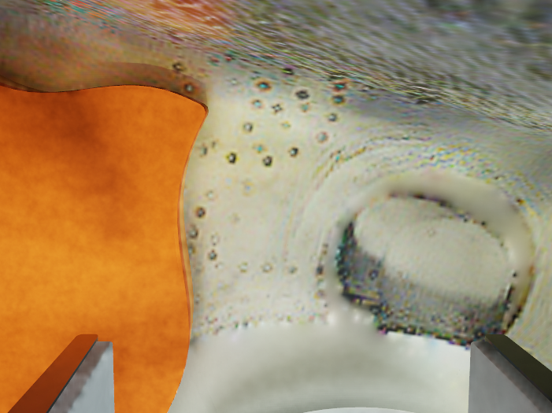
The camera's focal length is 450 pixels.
Prompt: Measured only along the gripper's pointing direction, how far away from the fingertips is the surface at (450, 350)?
Response: approx. 7.3 cm

Prompt: Measure the gap from the fingertips to the surface at (81, 74).
Response: approx. 10.9 cm

Prompt: left or right for the surface at (450, 350)
Response: right

